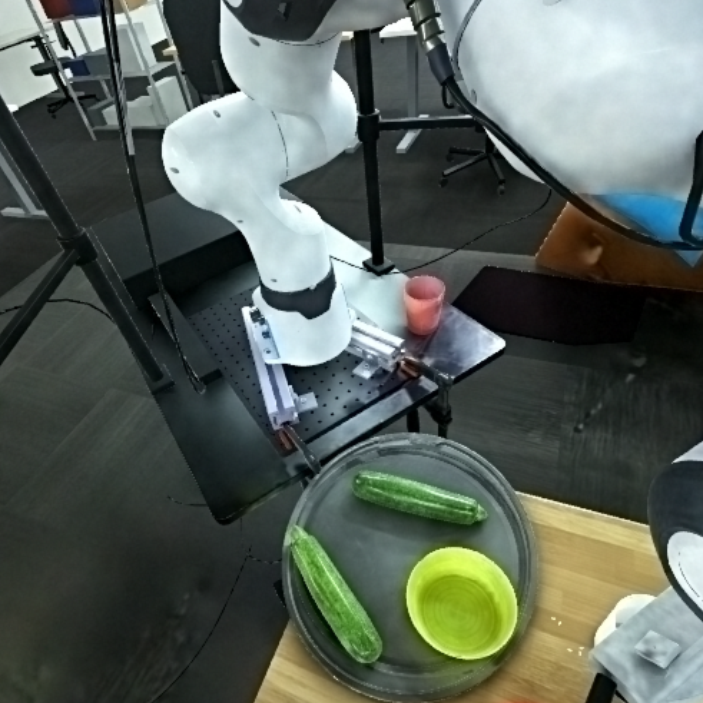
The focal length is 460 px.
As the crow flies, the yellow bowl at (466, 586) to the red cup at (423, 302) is 47.3 cm.
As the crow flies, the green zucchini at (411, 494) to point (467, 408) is 115.4 cm.
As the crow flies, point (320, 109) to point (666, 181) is 37.8 cm.
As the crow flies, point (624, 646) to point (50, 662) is 155.5 cm.
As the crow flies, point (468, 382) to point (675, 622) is 155.6 cm.
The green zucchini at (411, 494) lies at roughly 61.5 cm from the camera.
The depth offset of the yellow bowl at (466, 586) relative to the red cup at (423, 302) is -28.6 cm.
